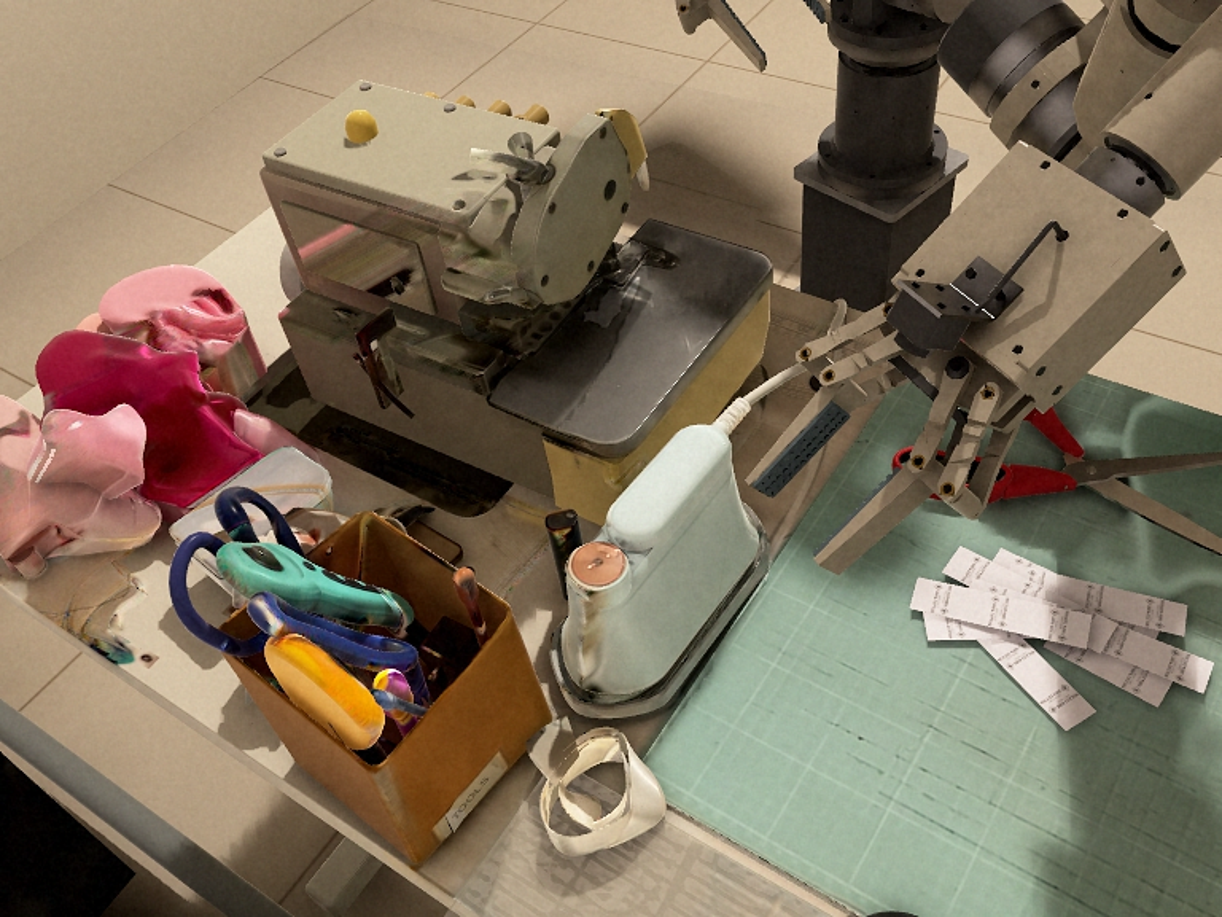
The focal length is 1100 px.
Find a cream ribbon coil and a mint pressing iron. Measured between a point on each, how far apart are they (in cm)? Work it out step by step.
Cream ribbon coil: pixel (638, 806), depth ≈ 61.5 cm
Mint pressing iron: pixel (664, 518), depth ≈ 63.2 cm
Offset across the image ≈ 16.1 cm
Depth offset = 63.2 − 61.5 = 1.7 cm
Total distance = √(offset across the image² + depth offset²) = √(16.1² + 1.7²) = 16.2 cm
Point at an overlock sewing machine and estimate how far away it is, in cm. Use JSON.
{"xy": [414, 280], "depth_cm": 74.9}
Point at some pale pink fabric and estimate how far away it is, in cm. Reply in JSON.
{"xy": [80, 513], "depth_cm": 77.8}
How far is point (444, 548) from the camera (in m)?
0.774
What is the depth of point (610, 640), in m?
0.633
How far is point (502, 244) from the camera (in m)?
0.683
